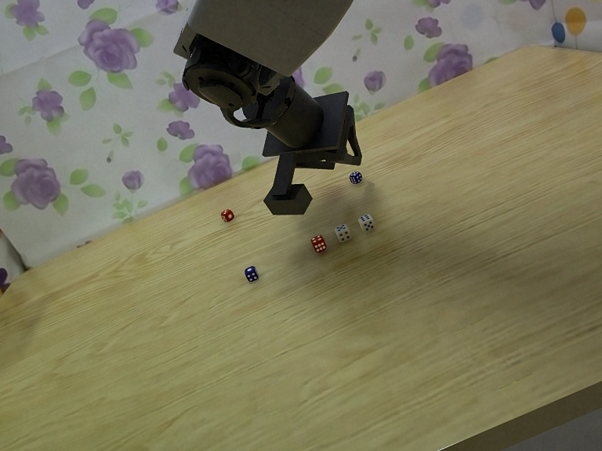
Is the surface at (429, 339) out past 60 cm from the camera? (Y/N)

N.

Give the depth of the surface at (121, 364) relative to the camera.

In camera coordinates, the surface at (121, 364) has a depth of 44.1 cm.

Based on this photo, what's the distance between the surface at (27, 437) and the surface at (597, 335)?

The estimated distance from the surface at (597, 335) to the surface at (27, 437) is 47.6 cm.

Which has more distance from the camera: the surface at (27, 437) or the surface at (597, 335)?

Given the surface at (597, 335) and the surface at (27, 437), the farther one from the lens is the surface at (27, 437).

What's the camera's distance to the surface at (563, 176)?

The distance between the lens and the surface at (563, 176) is 42.4 cm.

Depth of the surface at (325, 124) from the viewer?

Relative to the camera, the surface at (325, 124) sits at a depth of 46.3 cm.

